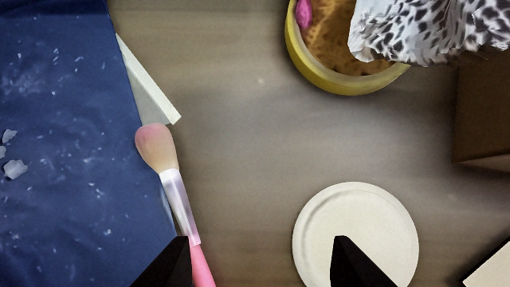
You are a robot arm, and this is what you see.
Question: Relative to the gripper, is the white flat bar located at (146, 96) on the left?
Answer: Yes

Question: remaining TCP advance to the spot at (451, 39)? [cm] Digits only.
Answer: 11.2

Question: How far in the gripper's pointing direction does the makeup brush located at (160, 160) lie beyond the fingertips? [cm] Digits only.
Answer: 13.8

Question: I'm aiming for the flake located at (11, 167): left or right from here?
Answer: left

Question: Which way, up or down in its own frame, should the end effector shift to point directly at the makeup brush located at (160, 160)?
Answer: down

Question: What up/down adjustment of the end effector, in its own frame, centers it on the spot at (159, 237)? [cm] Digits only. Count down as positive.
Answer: 10.8

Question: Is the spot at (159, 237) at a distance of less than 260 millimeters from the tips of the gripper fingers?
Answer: Yes

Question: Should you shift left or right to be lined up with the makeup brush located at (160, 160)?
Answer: left

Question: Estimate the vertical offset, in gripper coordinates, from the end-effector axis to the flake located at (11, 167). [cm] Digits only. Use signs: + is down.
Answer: 7.0

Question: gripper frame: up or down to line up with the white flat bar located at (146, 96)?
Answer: down

